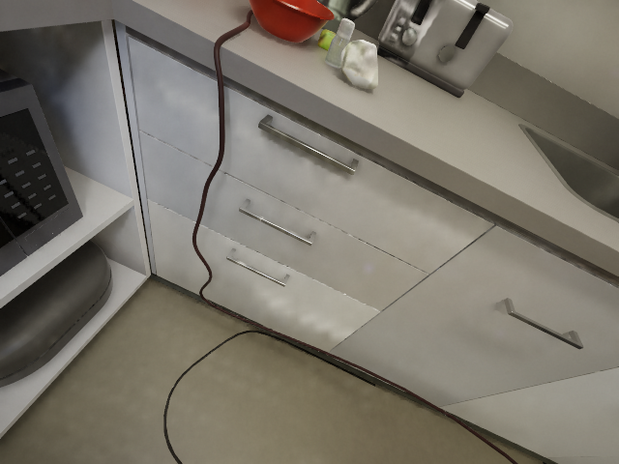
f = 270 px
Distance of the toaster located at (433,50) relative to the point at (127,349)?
123.0 cm
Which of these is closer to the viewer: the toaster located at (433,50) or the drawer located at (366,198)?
the drawer
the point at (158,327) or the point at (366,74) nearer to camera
the point at (366,74)
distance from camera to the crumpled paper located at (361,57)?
41.2 cm
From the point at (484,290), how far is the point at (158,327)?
99.9 cm
